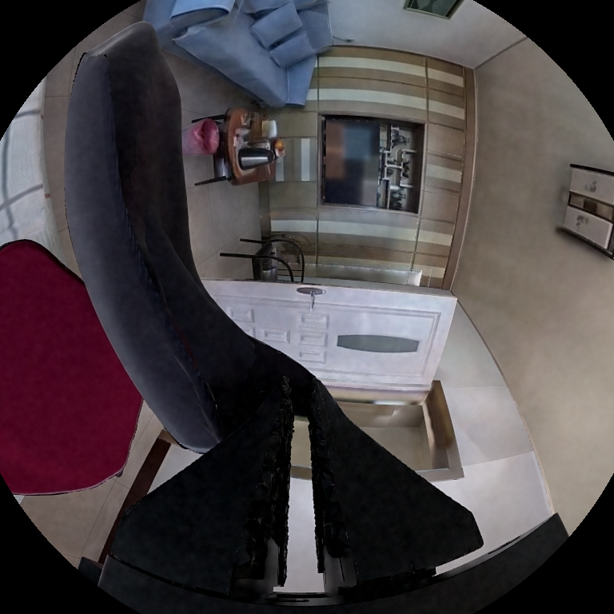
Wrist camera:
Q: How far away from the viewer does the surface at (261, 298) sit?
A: Roughly 159.2 cm.
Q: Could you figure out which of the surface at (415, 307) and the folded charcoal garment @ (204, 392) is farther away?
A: The surface at (415, 307).
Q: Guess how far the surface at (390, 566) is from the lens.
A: Roughly 1.5 cm.
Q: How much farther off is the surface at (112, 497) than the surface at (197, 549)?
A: Roughly 69.1 cm.
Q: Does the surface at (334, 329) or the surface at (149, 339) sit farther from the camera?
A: The surface at (334, 329).
